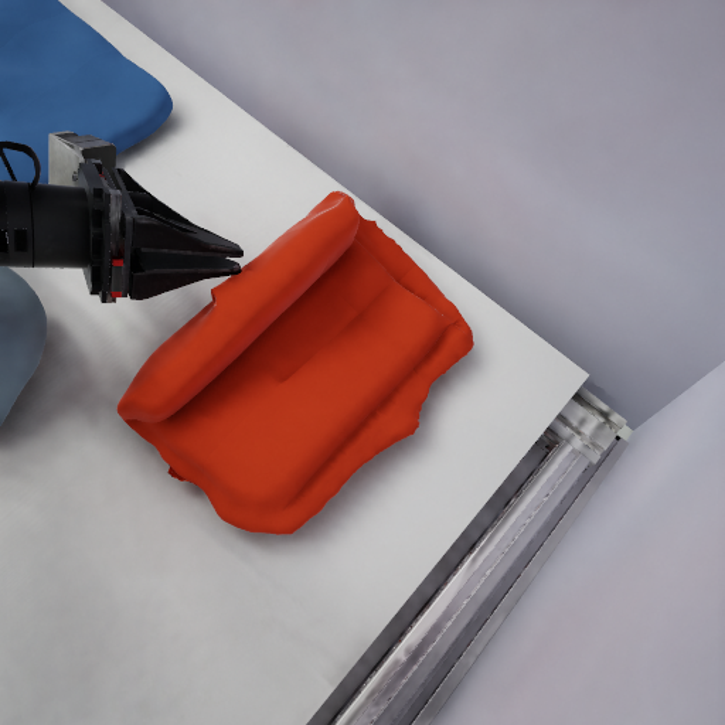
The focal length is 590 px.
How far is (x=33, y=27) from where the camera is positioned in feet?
2.093

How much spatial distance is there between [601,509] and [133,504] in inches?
14.73

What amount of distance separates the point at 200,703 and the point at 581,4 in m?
0.520

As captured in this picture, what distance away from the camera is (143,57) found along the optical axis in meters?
0.700

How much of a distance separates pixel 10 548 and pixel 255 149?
1.476 ft

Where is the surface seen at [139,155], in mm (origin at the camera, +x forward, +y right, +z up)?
(629, -237, 221)

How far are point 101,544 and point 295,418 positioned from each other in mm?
176

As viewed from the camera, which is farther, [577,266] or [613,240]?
[577,266]

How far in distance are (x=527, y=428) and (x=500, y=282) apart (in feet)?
0.528

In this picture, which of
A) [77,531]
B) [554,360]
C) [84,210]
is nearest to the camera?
[84,210]

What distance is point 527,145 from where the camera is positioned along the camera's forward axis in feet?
1.533

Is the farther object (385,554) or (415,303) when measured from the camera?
(415,303)

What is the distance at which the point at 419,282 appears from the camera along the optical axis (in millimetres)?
536

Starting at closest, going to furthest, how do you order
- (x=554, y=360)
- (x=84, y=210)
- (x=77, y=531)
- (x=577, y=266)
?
(x=84, y=210) < (x=77, y=531) < (x=577, y=266) < (x=554, y=360)

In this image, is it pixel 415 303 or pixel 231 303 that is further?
pixel 415 303

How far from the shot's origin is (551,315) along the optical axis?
22.91 inches

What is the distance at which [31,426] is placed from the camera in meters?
0.484

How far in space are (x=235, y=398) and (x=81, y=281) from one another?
0.727ft

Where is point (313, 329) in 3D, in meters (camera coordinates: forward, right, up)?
(0.486, -0.040, 0.027)

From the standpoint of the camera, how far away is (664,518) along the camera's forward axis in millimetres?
335

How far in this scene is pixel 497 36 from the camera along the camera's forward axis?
0.423m

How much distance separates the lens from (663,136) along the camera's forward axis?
1.273 feet

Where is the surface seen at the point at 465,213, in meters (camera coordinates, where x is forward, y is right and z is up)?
(0.570, 0.099, 0.144)
